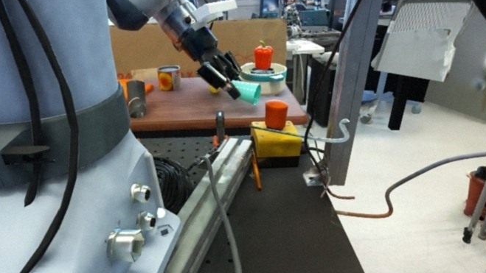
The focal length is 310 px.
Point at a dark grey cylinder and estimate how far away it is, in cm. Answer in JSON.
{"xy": [134, 111], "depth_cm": 71.7}
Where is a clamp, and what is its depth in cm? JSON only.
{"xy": [220, 130], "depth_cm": 57.7}
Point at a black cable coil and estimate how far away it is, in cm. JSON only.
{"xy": [167, 181], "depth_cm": 41.0}
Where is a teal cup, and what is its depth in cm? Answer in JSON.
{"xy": [253, 91], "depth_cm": 68.3}
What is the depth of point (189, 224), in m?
0.353
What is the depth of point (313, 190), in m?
0.471
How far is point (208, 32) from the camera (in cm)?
68.3
